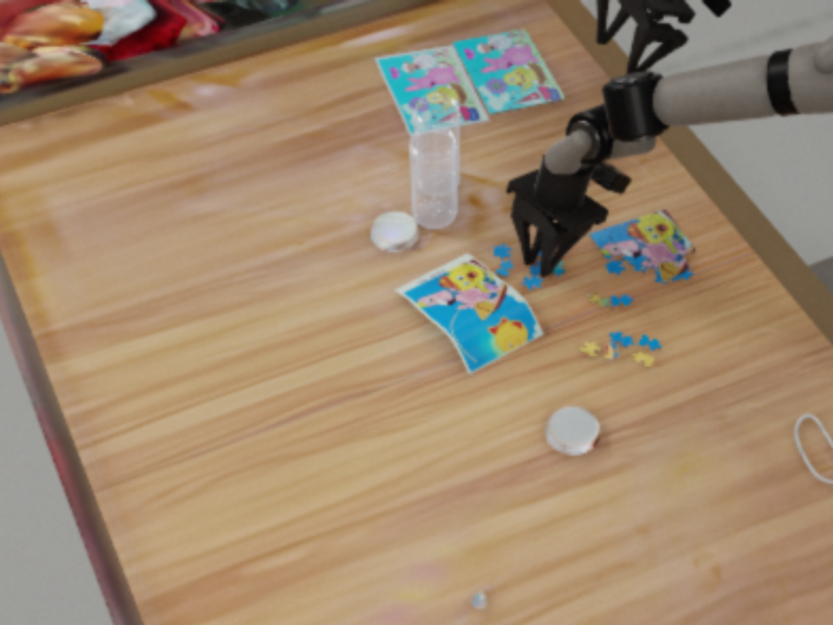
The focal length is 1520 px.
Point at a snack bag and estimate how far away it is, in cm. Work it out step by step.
Pixel: (168, 26)
Opposite edges: (112, 59), (177, 9)
Size in the image = √((177 - 112)² + (59 - 9)²) = 82 px
Physical size ≈ 11.0 cm
Depth = focal length · physical size / size in the image = 1520 · 11.0 / 82 = 203.9 cm
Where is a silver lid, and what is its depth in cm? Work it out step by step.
Pixel: (575, 426)
Opposite edges: (545, 431), (599, 431)
Size in the image = 599 - 545 = 54 px
Physical size ≈ 5.7 cm
Depth = focal length · physical size / size in the image = 1520 · 5.7 / 54 = 160.4 cm
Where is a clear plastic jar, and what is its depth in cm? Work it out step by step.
Pixel: (424, 153)
Opposite edges: (433, 125), (433, 228)
Size in the image = 228 - 125 = 103 px
Physical size ≈ 12.3 cm
Depth = focal length · physical size / size in the image = 1520 · 12.3 / 103 = 181.5 cm
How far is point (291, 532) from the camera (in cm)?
154.9
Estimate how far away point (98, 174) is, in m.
1.890
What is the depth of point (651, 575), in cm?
150.4
